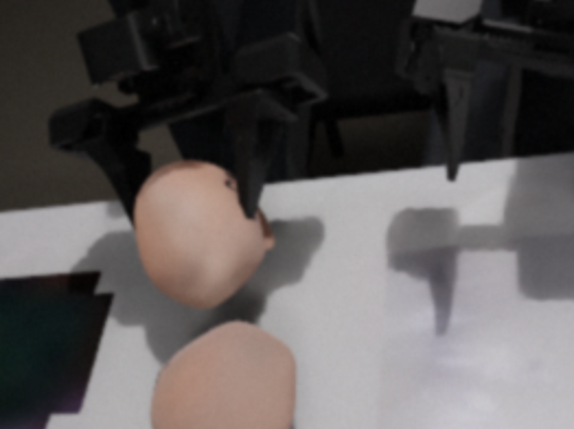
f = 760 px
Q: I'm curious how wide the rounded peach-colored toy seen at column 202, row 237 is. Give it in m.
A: 0.092 m
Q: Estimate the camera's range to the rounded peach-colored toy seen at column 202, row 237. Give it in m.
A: 0.453 m
